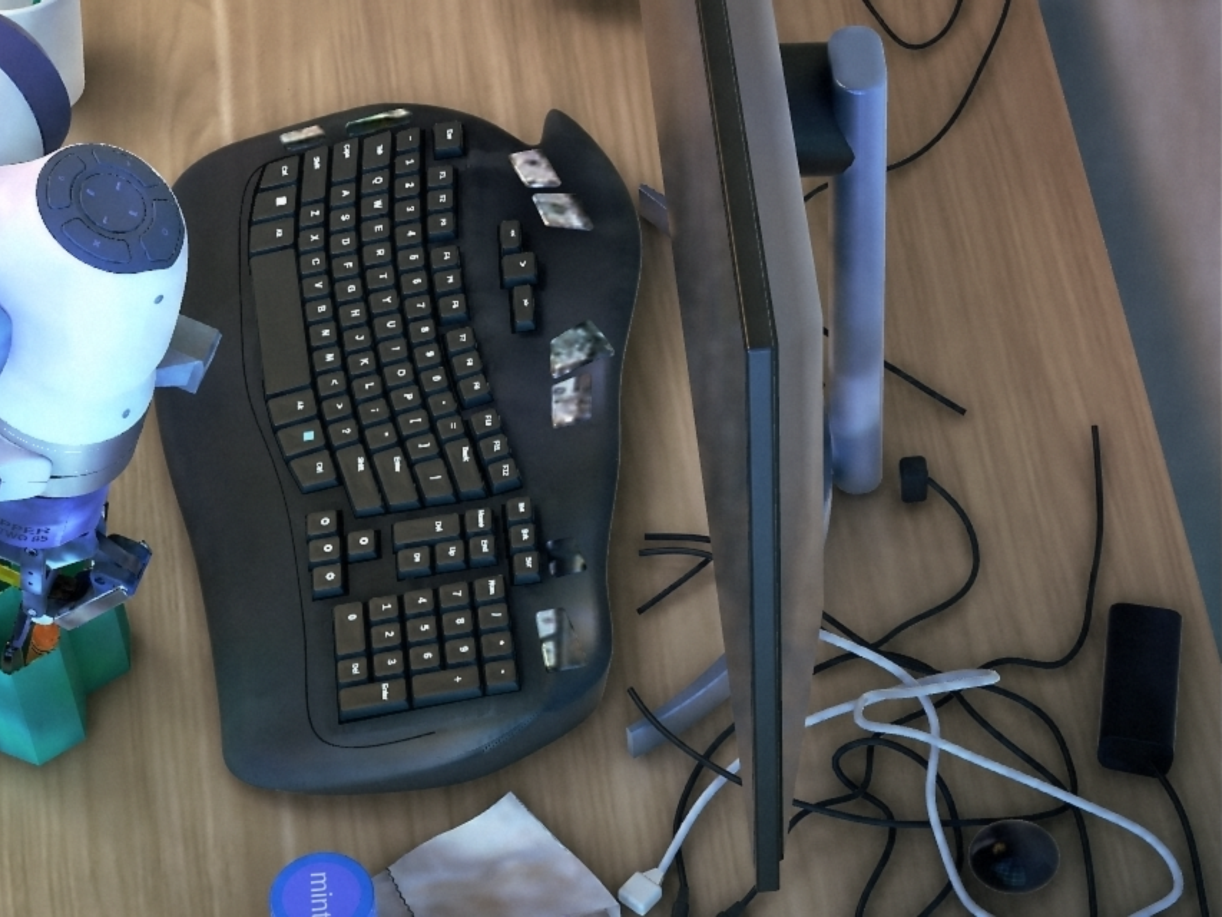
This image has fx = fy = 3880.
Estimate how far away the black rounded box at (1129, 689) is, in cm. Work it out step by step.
Actual size: about 4.0 cm
Endpoints: (1101, 687), (1177, 693)
Size in the image = sqrt((1177 - 1101)^2 + (693 - 687)^2) = 76 px
Distance = focal length * actual size / size in the image = 3880 * 4.0 / 76 = 204.2 cm
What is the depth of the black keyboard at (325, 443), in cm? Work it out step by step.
Actual size: about 27.6 cm
Endpoints: (159, 431), (618, 466)
Size in the image = sqrt((618 - 159)^2 + (466 - 431)^2) = 460 px
Distance = focal length * actual size / size in the image = 3880 * 27.6 / 460 = 232.8 cm
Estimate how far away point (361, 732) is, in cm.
209.9
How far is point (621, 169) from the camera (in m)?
2.390
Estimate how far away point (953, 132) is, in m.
2.390
